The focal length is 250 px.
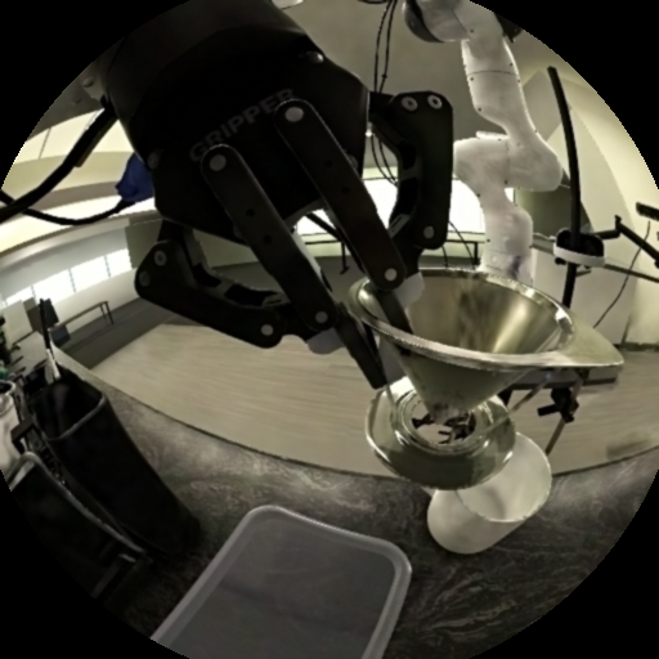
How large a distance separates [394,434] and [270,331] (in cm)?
9.7

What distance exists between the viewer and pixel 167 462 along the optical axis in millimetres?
232

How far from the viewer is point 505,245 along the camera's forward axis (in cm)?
37.6

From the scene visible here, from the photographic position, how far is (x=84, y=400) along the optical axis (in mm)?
137

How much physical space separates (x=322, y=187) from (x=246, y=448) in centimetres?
28.9

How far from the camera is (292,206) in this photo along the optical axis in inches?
2.65

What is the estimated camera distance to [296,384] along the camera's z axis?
179.8 cm

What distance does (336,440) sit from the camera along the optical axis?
1.28 m

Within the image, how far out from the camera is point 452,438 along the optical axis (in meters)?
0.41

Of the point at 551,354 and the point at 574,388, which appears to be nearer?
the point at 551,354

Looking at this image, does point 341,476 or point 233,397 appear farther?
point 233,397

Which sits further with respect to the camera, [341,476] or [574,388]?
[574,388]

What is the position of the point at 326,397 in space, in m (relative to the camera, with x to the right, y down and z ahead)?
(-0.022, 0.460, 1.637)

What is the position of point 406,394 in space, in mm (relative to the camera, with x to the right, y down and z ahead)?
(53, 45, 160)

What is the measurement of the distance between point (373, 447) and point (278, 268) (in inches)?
4.24

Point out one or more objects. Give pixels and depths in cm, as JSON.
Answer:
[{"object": "coffee dripper stand", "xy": [393, 442], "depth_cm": 12.6}, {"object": "cone-shaped coffee filter", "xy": [489, 318], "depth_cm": 12.4}, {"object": "cutlery caddy", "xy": [92, 427], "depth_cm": 8.9}]

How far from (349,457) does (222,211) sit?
1.31 m

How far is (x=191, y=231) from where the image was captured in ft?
0.26
